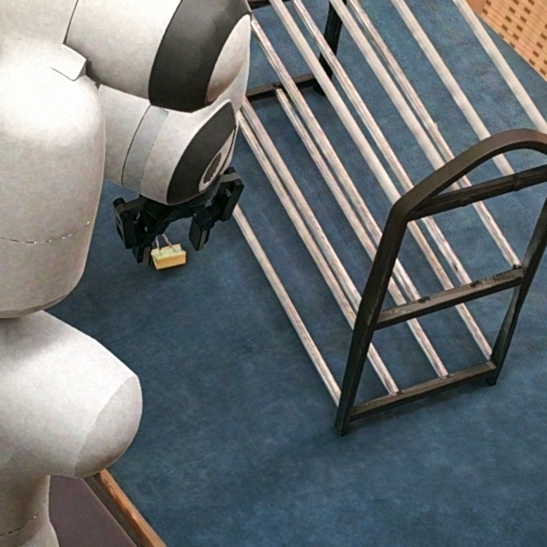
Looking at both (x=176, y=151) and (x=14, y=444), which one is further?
(x=176, y=151)

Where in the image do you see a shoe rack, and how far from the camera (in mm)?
(379, 279), 1713 mm

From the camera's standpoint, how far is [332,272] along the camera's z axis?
6.721ft

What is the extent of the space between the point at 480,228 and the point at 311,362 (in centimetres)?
27.6

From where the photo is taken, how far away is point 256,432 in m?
1.917

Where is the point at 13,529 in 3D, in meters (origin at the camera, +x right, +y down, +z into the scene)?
(-0.224, 0.221, 1.634)

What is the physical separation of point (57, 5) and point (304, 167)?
856 mm

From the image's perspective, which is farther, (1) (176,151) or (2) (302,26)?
(2) (302,26)

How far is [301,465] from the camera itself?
6.239 ft

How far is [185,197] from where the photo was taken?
5.623ft

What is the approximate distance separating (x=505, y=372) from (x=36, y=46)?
84.8 cm

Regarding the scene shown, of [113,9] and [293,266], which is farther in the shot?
[293,266]

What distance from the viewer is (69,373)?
144.8 centimetres

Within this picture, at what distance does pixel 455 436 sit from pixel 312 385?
15.5cm

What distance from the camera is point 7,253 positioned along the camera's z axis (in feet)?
4.404

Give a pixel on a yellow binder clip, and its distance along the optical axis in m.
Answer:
(170, 257), 2.016 m

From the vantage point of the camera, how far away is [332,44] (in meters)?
2.111

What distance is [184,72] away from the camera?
1.293 m

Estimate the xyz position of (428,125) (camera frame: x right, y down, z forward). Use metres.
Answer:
(0.157, -0.150, 1.923)
